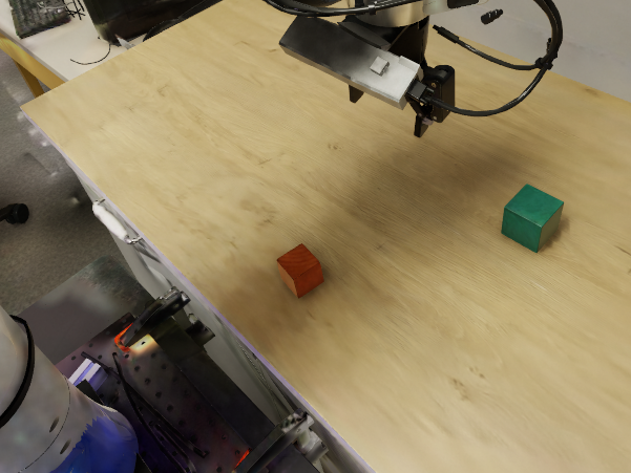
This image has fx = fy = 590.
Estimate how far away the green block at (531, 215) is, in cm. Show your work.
Real size ~ 6.8 cm
Edge pixels: (517, 242), (544, 193)
Apparent size = sqrt((544 - 517)**2 + (242 - 193)**2) = 56 px
Depth = focal length * real size / apparent size = 590 * 6.8 / 56 = 71.6 cm
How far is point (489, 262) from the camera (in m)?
0.709
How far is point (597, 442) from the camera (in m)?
0.552
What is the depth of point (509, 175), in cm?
80.5
